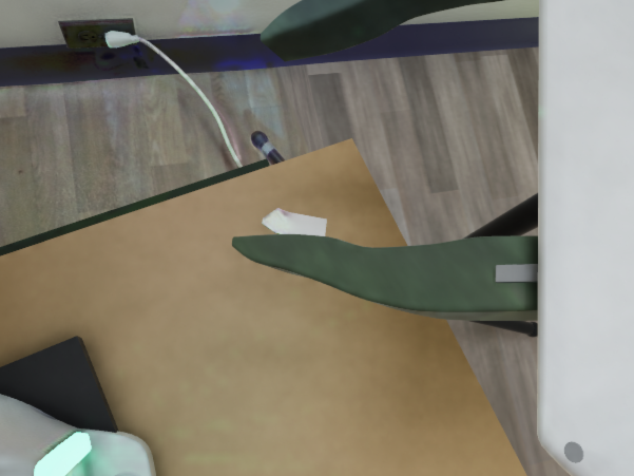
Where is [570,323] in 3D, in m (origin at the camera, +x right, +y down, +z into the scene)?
(0.057, 0.019, 0.128)

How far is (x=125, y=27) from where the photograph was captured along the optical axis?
39.73 inches

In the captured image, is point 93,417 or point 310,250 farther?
point 93,417

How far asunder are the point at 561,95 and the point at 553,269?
0.04 metres

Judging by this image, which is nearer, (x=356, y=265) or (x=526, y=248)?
(x=526, y=248)

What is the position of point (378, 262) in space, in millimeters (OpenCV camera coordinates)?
(18, 7, 167)

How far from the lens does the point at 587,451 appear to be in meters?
0.12

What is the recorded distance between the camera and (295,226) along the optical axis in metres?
0.31

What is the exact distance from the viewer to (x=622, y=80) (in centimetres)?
13.6

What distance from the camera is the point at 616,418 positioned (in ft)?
0.39

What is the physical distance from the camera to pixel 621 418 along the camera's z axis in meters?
0.12

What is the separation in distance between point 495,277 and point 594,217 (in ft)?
0.09

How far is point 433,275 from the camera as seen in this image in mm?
157

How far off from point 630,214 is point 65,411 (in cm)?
23.7

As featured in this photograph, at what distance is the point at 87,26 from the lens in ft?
3.24

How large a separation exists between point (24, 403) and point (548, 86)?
0.24 m
